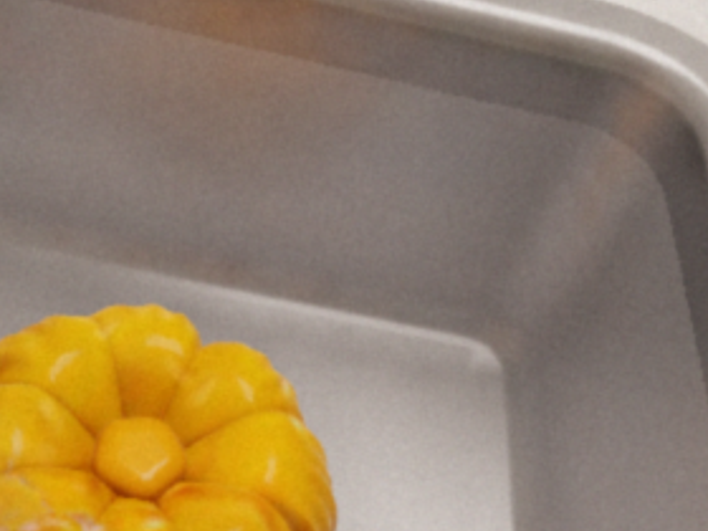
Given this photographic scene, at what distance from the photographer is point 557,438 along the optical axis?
0.626 ft

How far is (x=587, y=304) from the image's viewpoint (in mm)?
192

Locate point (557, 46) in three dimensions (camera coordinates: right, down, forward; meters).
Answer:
(0.032, -0.035, 0.170)

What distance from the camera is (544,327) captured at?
8.11 inches

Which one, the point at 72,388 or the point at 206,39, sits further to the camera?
the point at 206,39

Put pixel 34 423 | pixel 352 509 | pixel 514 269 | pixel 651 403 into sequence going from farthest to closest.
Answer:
1. pixel 514 269
2. pixel 352 509
3. pixel 651 403
4. pixel 34 423

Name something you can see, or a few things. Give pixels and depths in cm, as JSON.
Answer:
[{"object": "orange pumpkin", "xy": [201, 509], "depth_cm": 13.0}]

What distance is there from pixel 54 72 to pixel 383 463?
0.089m

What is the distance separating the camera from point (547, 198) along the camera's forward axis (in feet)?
0.630

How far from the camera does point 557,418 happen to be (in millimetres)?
193

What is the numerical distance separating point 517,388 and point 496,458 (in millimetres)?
17

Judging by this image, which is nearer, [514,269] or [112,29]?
[112,29]

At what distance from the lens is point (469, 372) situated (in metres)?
0.209

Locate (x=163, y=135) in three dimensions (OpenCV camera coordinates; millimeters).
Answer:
(-34, -23, 186)

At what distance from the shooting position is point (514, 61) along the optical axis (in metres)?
0.172

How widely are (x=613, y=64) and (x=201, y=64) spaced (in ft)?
0.219

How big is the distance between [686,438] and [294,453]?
0.054 metres

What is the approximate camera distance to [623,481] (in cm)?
16.4
